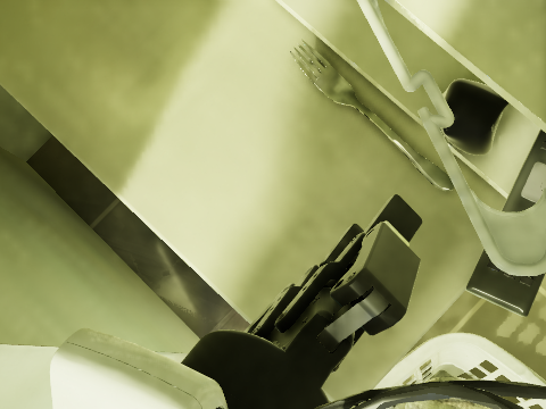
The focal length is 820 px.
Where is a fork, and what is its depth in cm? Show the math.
Pixel: (331, 89)
Endpoints: (293, 47), (445, 190)
Size in pixels = √((445 − 293)² + (190 − 47)²) = 209 px
Real size ≈ 17.7 cm
Distance from the camera = focal length × real size / size in pixels = 820 × 17.7 / 209 = 69.4 cm
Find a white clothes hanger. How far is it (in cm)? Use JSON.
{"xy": [532, 247], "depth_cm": 47.6}
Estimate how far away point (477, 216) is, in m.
0.48
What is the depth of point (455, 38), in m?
0.51
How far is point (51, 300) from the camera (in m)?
0.86
